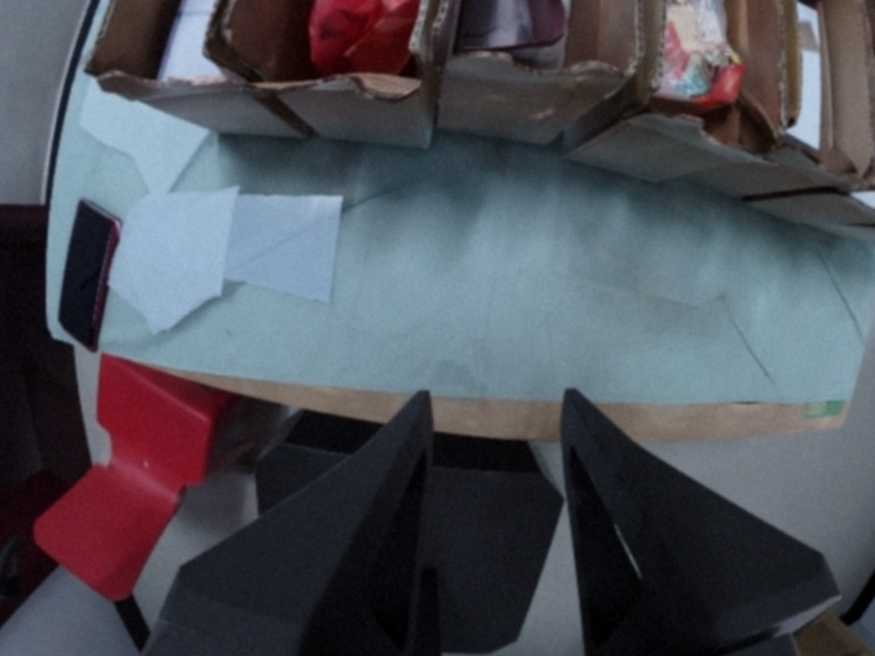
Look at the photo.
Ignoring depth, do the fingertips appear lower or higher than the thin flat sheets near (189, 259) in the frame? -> lower
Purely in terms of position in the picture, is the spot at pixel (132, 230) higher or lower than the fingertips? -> higher
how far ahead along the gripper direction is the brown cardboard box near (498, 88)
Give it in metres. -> 0.206
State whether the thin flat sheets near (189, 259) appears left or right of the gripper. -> left
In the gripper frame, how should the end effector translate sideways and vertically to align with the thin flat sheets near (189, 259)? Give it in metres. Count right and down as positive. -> -0.281, 0.058
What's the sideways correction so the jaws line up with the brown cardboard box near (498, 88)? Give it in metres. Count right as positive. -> 0.005
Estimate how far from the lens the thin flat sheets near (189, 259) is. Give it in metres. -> 0.337
